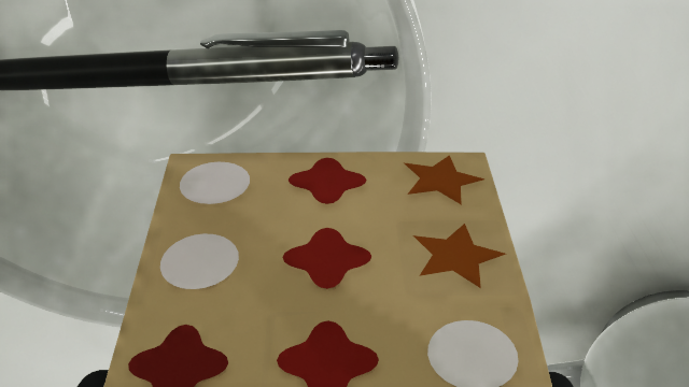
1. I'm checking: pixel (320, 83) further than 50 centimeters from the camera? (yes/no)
No.
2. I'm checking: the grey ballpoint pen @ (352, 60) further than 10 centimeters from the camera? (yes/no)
Yes.
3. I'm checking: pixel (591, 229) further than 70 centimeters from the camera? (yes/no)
No.
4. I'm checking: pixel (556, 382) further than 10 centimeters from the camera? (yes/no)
Yes.
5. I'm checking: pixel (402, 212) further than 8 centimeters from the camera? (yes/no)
Yes.
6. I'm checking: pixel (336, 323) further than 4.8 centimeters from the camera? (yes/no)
Yes.
